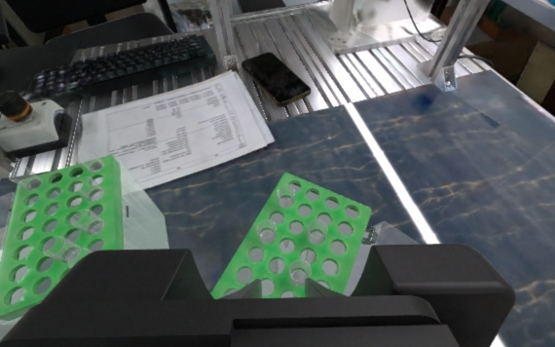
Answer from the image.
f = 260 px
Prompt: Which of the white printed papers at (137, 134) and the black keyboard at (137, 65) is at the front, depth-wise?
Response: the white printed papers

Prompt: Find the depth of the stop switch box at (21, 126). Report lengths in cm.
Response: ~42 cm

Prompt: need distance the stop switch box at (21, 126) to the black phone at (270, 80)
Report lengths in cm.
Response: ~41 cm

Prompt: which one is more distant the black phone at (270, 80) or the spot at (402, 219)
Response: the black phone at (270, 80)

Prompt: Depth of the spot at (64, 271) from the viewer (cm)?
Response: ~20 cm

